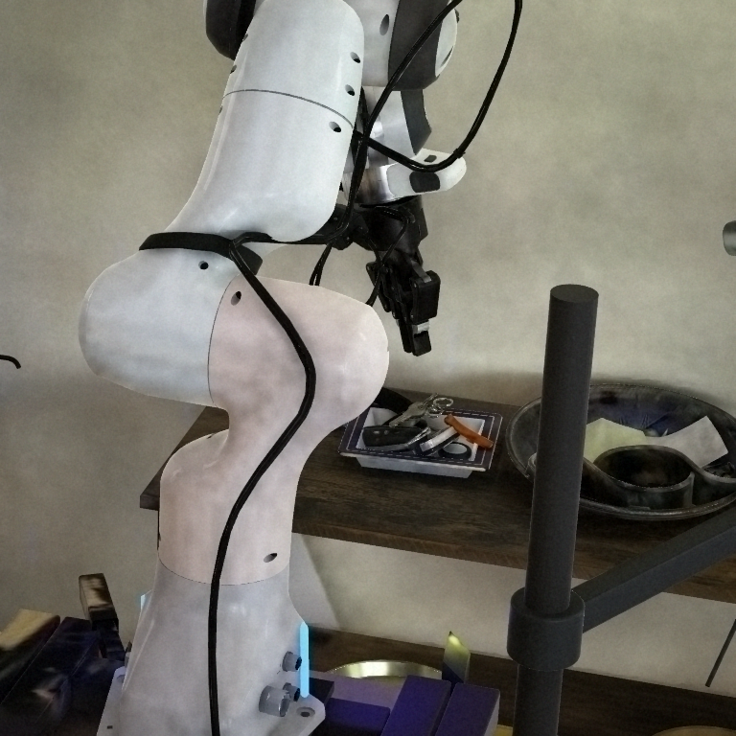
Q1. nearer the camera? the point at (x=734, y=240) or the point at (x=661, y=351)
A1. point at (x=734, y=240)

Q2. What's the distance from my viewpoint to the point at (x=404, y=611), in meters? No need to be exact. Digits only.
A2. 3.0

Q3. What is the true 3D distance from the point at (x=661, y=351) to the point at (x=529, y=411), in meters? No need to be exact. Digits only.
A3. 0.2

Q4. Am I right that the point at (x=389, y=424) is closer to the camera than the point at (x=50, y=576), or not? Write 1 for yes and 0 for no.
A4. 1

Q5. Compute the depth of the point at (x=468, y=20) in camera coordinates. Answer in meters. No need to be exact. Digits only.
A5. 2.7

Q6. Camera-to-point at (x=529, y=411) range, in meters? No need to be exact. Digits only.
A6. 2.7

